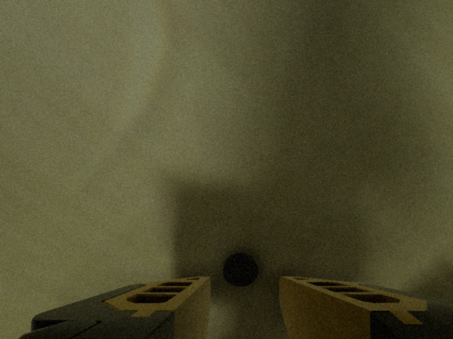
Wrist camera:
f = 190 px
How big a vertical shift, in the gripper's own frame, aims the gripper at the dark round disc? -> I'd say 9 mm up.
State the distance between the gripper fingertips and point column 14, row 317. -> Roughly 135 mm.
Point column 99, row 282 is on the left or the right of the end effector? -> Left.
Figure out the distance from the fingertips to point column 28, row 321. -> I'd put it at 129 mm.
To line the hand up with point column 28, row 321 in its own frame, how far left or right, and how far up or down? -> In the tool frame, pointing the fingers straight at point column 28, row 321 calls for a shift of 124 mm to the left and 29 mm down.
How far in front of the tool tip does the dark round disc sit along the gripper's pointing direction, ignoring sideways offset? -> I'd say 8 mm.
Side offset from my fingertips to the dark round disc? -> Estimate: 1 mm to the left.
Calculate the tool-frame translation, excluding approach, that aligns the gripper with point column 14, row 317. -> It's 132 mm to the left and 26 mm down in the gripper's frame.
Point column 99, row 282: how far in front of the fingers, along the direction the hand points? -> Approx. 14 mm.
